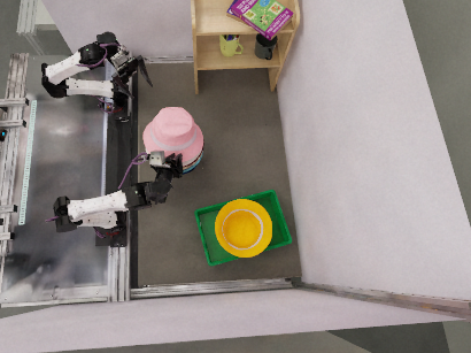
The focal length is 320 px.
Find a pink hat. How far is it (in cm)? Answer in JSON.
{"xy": [174, 128], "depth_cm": 115.7}
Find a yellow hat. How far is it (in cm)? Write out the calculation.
Location: (239, 227)
Endpoints: (243, 198), (243, 257)
Span in pixels = 257 - 198 = 59 px
True span ~ 24.4 cm
Distance = focal length * true span / span in pixels = 320 * 24.4 / 59 = 132.3 cm
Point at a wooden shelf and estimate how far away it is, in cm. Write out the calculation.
Location: (205, 20)
Endpoints: (192, 36), (296, 33)
Span in pixels = sqrt((296 - 192)**2 + (36 - 33)**2) = 104 px
True span ~ 40.6 cm
Distance = focal length * true span / span in pixels = 320 * 40.6 / 104 = 124.9 cm
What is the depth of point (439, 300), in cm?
54.2
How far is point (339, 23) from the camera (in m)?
0.935
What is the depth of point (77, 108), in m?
1.574
